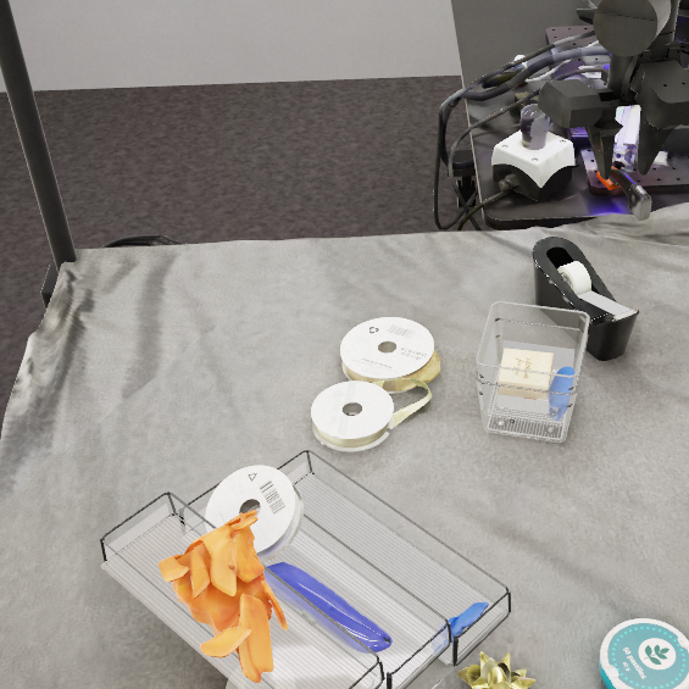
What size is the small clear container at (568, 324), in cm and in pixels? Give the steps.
True size ≈ 10.6 cm
Opposite edges: (480, 339), (582, 353)
Size in pixels = √((582 − 480)² + (353 − 339)²) = 103 px
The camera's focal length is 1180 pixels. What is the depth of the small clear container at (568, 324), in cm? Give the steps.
Depth = focal length × true size / size in pixels = 1180 × 10.6 / 103 = 121.4 cm
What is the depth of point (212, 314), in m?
1.332
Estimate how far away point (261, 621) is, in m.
0.886
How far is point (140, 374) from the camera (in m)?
1.253
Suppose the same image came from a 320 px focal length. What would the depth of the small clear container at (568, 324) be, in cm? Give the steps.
Depth = focal length × true size / size in pixels = 320 × 10.6 / 103 = 32.9 cm
